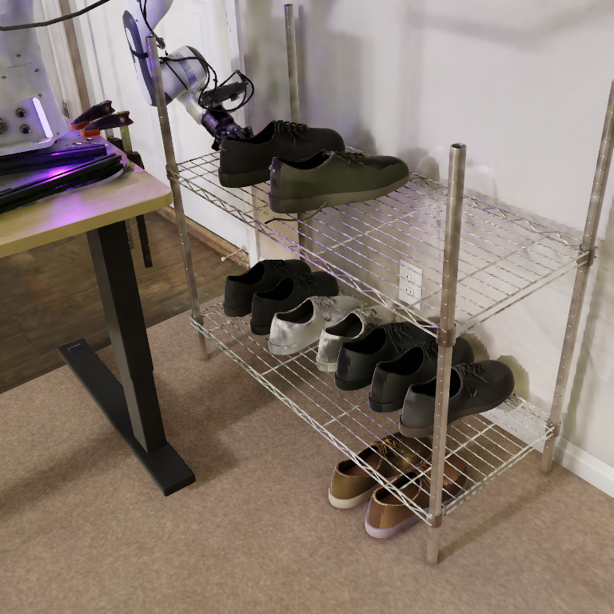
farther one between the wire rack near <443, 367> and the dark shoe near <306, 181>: the dark shoe
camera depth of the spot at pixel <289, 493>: 1.64 meters
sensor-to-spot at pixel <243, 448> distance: 1.76 meters
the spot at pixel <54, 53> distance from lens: 2.84 meters
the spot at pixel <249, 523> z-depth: 1.57 meters
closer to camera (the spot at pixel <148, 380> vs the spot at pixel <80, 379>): the spot at pixel <148, 380>
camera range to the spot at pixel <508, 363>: 1.70 meters
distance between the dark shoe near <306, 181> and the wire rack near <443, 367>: 0.51 meters
